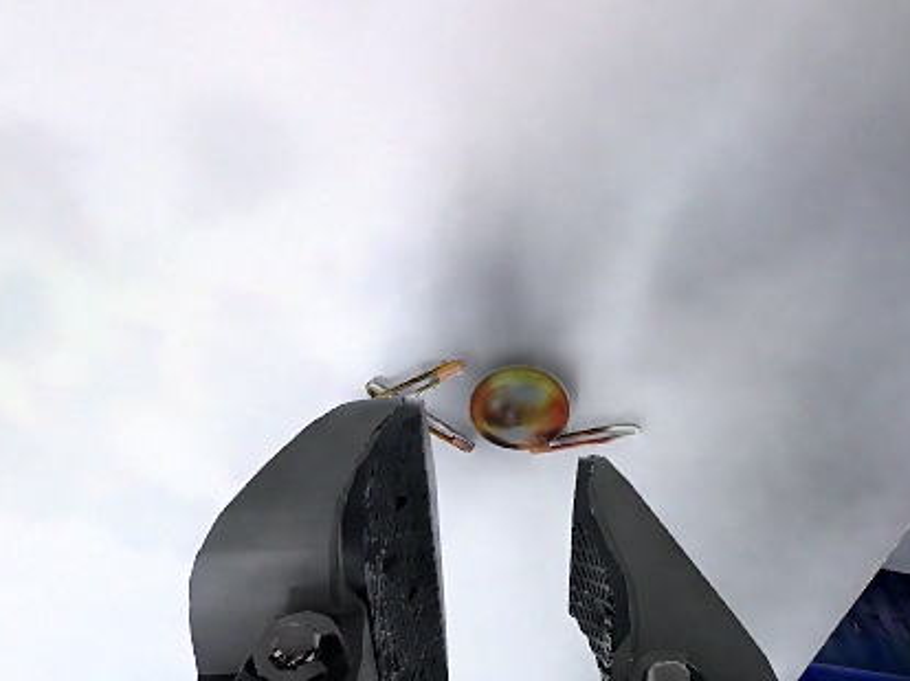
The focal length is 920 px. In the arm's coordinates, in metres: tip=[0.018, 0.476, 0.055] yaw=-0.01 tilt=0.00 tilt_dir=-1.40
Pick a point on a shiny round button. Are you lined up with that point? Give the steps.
Shiny round button: pixel (524, 422)
Where the gripper would land: (512, 380)
Offset right in the image ≈ 0.002 m
Offset up in the image ≈ -0.008 m
Image right, in the arm's axes = (cos(yaw), sin(yaw)) = (cos(-0.01), sin(-0.01)) = (1.000, -0.010)
Image up, in the arm's axes = (-sin(yaw), cos(yaw)) = (0.010, 1.000)
Move = offset right × image right + offset up × image up = 0.002 × (1.000, -0.010) + (-0.008) × (0.010, 1.000) = (0.002, -0.008) m
Target = tip + move = (0.018, 0.476) + (0.002, -0.008) = (0.020, 0.468) m
Length of the move = √(0.002² + (-0.008)²) = 0.008 m
Lined up (within 0.02 m)? 0.008 < 0.02, so yes
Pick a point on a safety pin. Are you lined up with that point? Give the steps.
Safety pin: pixel (442, 376)
Where the gripper would land: (512, 380)
Offset right in the image ≈ -0.013 m
Offset up in the image ≈ -0.001 m
Image right, in the arm's axes = (cos(yaw), sin(yaw)) = (cos(-0.01), sin(-0.01)) = (1.000, -0.010)
Image up, in the arm's axes = (-sin(yaw), cos(yaw)) = (0.010, 1.000)
Move = offset right × image right + offset up × image up = -0.013 × (1.000, -0.010) + (-0.001) × (0.010, 1.000) = (-0.013, -0.001) m
Target = tip + move = (0.018, 0.476) + (-0.013, -0.001) = (0.005, 0.475) m
Length of the move = √((-0.013)² + (-0.001)²) = 0.013 m
Lined up (within 0.02 m)? 0.013 < 0.02, so yes
